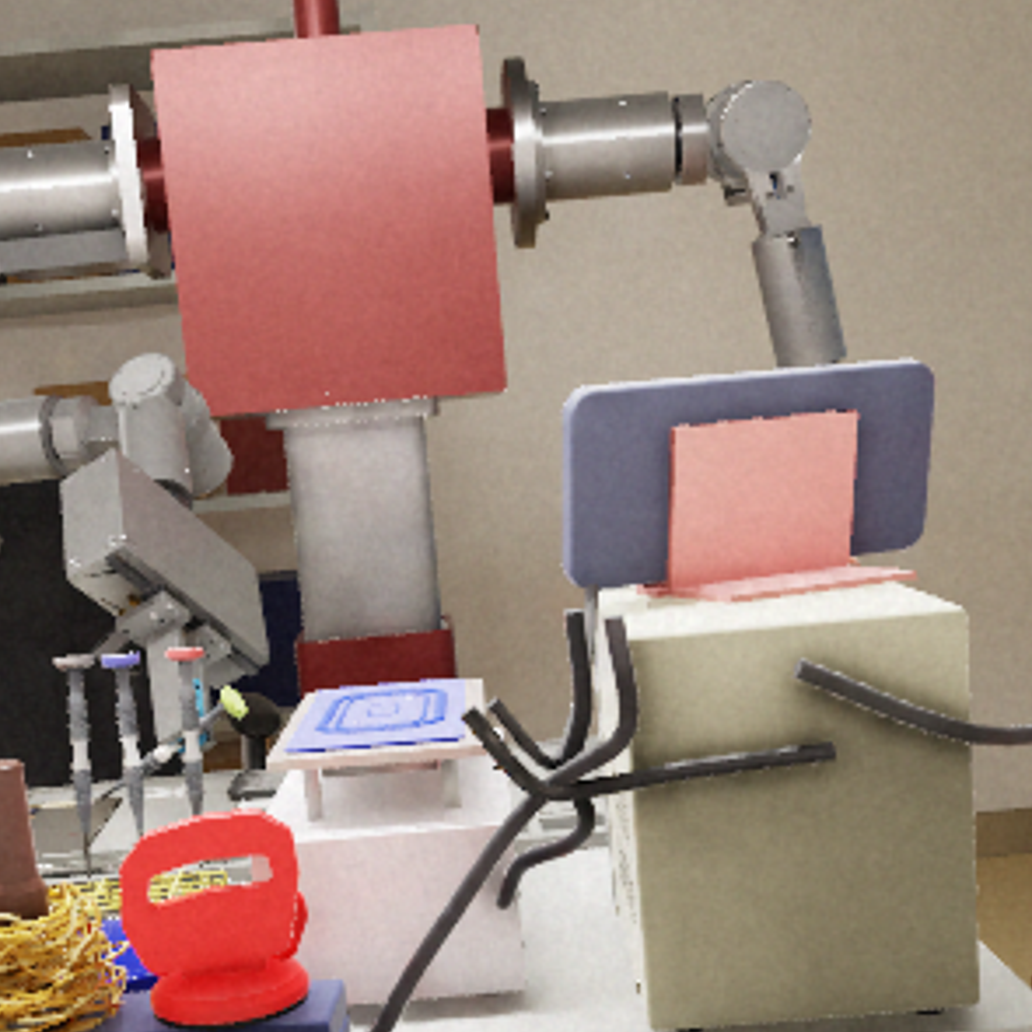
Which is the closer of the two, the pink stand near (760, 540) or the red suction lifter near (215, 956)? Reply in plain English.
=> Between the red suction lifter near (215, 956) and the pink stand near (760, 540), the nearer to the camera turns out to be the red suction lifter.
Hey, how wide's the red suction lifter near (215, 956)? Reply in plain English.
=> The estimated width of the red suction lifter near (215, 956) is 6.5 centimetres.
Distance from the red suction lifter near (215, 956) to the phone near (606, 425)? Reply in plain English.
=> Measured in 3D, the distance from the phone near (606, 425) to the red suction lifter near (215, 956) is 24.9 centimetres.
